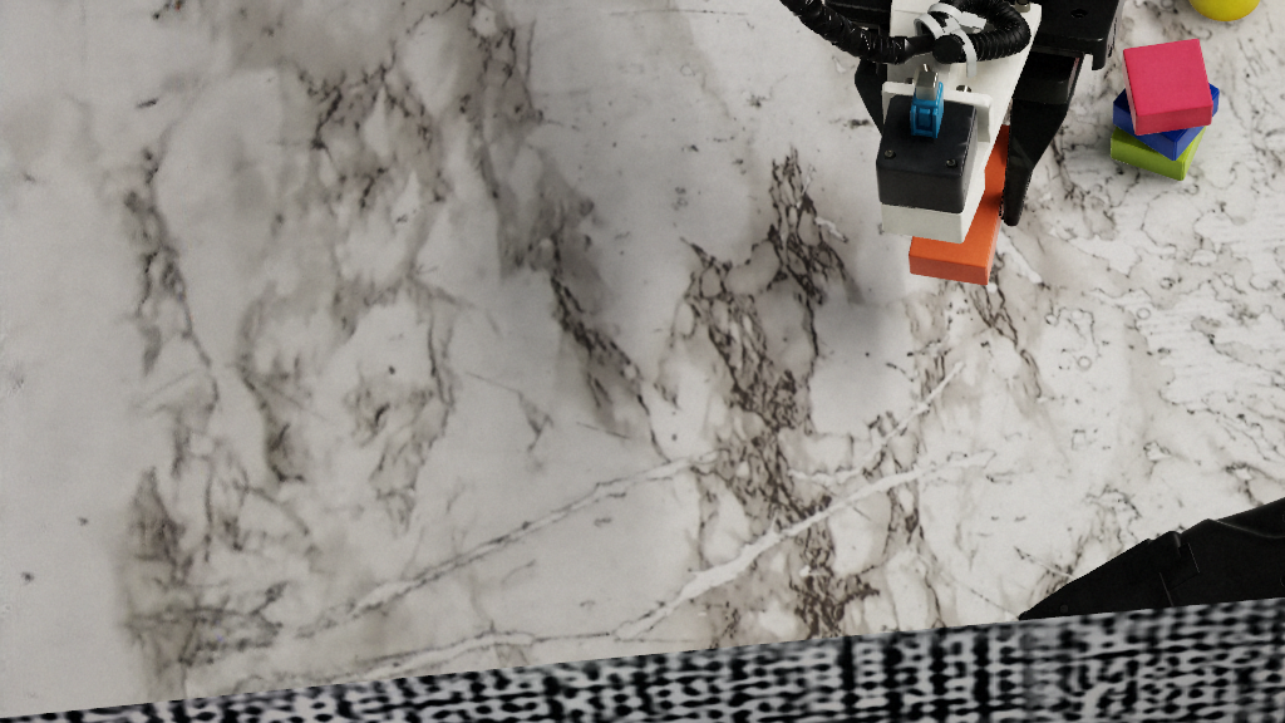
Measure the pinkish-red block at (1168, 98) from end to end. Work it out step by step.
Actual span ≈ 3.3 cm
Opposite edges: (1161, 44), (1173, 130)
Span in the image = √((1173 − 1161)² + (130 − 44)²) = 87 px
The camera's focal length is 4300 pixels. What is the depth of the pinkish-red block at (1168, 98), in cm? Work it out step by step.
Distance = focal length × actual span ÷ span in the image = 4300 × 3.3 ÷ 87 = 163.1 cm
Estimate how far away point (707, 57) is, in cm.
169.7
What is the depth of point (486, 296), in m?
1.654
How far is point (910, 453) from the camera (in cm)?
160.9
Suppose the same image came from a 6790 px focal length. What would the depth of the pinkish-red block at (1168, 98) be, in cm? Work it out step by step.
Distance = focal length × actual span ÷ span in the image = 6790 × 3.3 ÷ 87 = 257.6 cm
